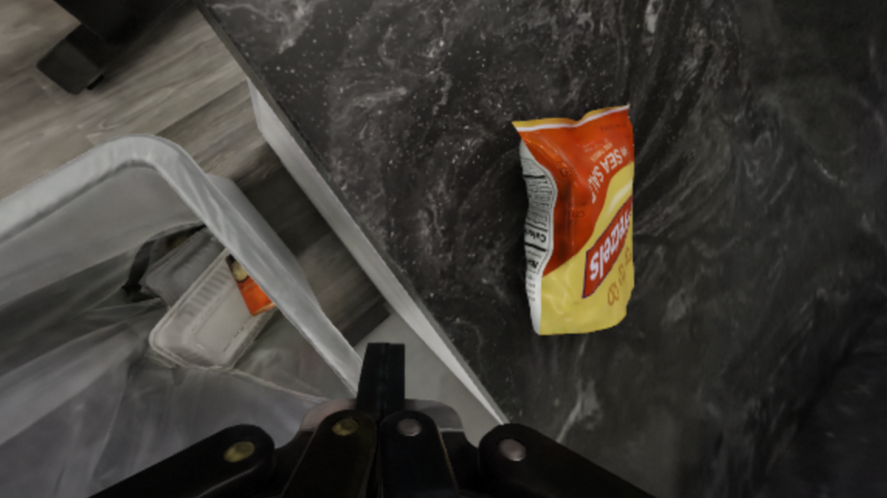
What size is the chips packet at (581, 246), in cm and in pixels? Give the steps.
True size ≈ 12.7 cm
Endpoints: (571, 119), (589, 331)
Size in pixels = √((589 - 571)² + (331 - 119)²) = 213 px
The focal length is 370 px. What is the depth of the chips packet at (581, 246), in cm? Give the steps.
Distance = focal length × true size / size in pixels = 370 × 12.7 / 213 = 22.1 cm
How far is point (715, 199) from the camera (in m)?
0.302
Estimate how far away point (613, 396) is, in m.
0.276
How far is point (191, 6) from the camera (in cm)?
90.9
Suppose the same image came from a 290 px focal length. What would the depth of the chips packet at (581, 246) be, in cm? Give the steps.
Distance = focal length × true size / size in pixels = 290 × 12.7 / 213 = 17.3 cm
